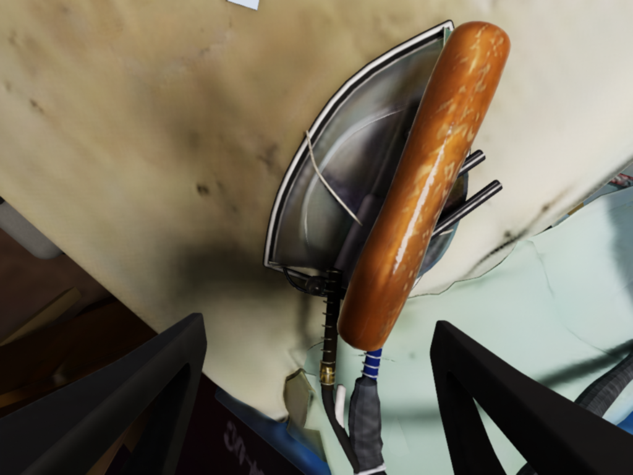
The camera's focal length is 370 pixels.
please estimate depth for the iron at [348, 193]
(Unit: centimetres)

23 centimetres

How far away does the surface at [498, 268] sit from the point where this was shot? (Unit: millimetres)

305 millimetres

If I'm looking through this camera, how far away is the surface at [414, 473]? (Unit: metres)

0.35 metres

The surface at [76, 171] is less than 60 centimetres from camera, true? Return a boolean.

true

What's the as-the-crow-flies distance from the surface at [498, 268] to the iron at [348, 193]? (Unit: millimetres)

159 millimetres

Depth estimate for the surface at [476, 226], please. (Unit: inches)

12 inches

